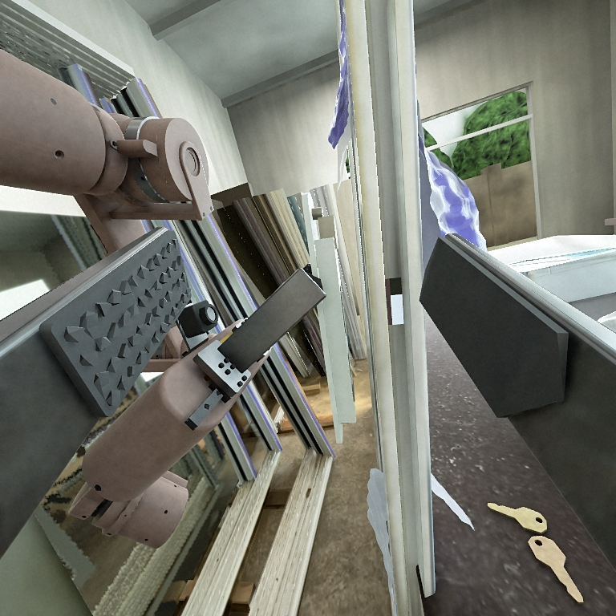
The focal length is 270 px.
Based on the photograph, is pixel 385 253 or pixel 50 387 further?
pixel 385 253

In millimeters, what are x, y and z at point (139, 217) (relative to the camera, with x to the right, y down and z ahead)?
(-219, -117, 344)

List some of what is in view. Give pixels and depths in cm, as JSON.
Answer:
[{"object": "white window lock", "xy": [318, 253], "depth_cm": 18.0}]

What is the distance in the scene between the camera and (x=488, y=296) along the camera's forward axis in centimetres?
6.2

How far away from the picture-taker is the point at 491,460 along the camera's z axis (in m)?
0.308

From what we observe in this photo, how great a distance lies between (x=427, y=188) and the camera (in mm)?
183

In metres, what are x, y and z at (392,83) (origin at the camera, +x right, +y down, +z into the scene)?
(0.047, -0.124, 0.147)

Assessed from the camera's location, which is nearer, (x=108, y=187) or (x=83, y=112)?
(x=83, y=112)

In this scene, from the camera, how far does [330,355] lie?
19.7 centimetres

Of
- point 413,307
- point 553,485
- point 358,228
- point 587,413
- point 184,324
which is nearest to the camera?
point 587,413

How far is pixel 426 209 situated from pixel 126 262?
18.8 cm

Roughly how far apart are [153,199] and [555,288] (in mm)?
863

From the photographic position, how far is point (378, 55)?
15.0cm

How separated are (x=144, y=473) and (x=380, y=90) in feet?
0.908

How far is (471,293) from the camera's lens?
68 millimetres

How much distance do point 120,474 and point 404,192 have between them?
0.801 feet

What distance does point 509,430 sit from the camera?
0.341m

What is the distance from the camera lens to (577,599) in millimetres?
188
